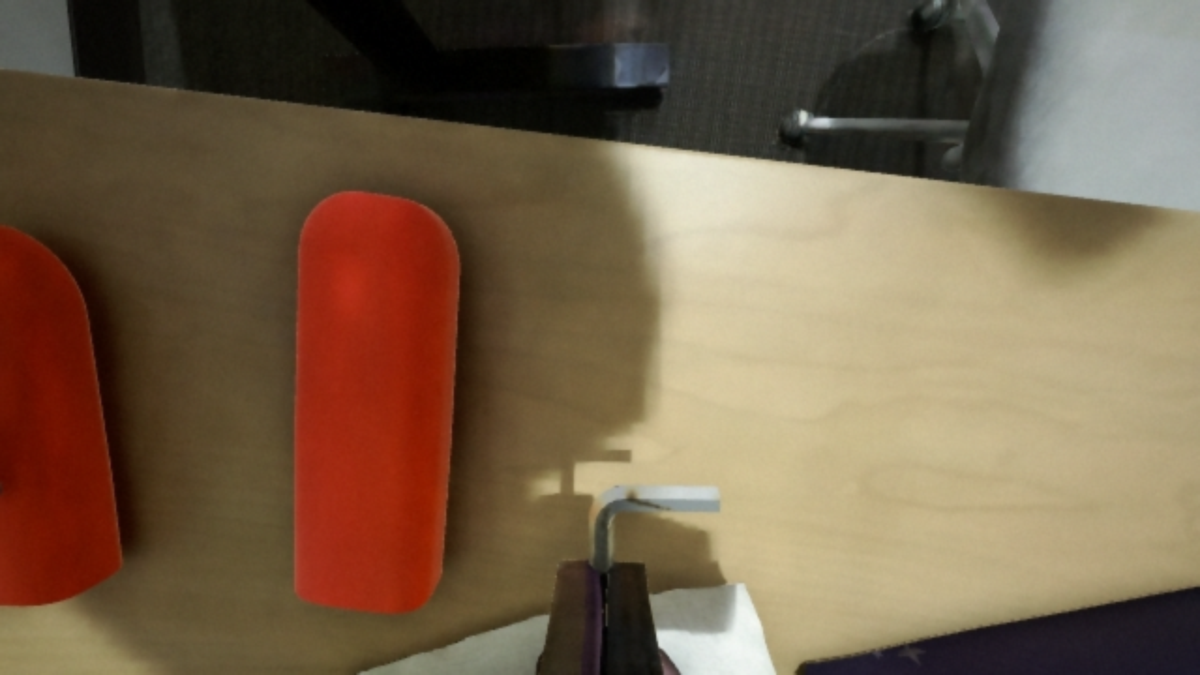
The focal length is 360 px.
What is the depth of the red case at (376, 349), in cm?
9.9
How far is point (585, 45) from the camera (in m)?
0.699
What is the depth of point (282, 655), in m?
0.129
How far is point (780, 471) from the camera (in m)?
0.115
